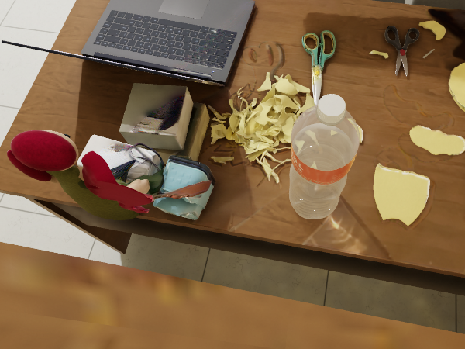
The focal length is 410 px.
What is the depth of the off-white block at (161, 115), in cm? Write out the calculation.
True size ≈ 11.4 cm
Opposite edges: (124, 111), (189, 119)
Size in pixels = √((189 − 124)² + (119 − 111)²) = 65 px
Distance from the camera = focal length × true size / size in pixels = 410 × 11.4 / 65 = 71.9 cm
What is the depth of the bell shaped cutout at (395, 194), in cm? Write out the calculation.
True size ≈ 9.3 cm
Opposite edges: (373, 189), (426, 203)
Size in pixels = √((426 − 373)² + (203 − 189)²) = 55 px
Distance from the camera = focal length × true size / size in pixels = 410 × 9.3 / 55 = 69.3 cm
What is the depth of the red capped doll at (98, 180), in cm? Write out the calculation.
True size ≈ 18.5 cm
Opposite edges: (10, 149), (151, 200)
Size in pixels = √((151 − 10)² + (200 − 149)²) = 150 px
Distance from the camera = focal length × true size / size in pixels = 410 × 18.5 / 150 = 50.6 cm
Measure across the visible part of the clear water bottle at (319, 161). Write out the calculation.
True size ≈ 8.0 cm
Opposite edges: (291, 160), (352, 164)
Size in pixels = √((352 − 291)² + (164 − 160)²) = 61 px
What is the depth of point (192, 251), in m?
1.39
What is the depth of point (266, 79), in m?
0.84
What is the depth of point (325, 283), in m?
1.33
